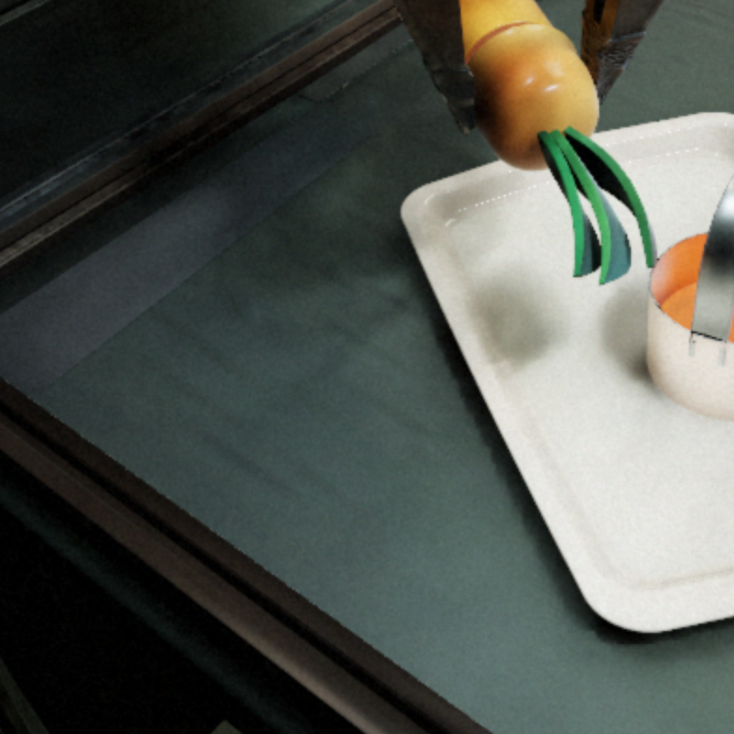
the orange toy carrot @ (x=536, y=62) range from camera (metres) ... 0.380
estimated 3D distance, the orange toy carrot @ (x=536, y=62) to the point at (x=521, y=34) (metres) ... 0.016
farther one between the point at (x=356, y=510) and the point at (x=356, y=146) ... point at (x=356, y=146)
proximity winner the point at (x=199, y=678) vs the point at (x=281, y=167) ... point at (x=199, y=678)
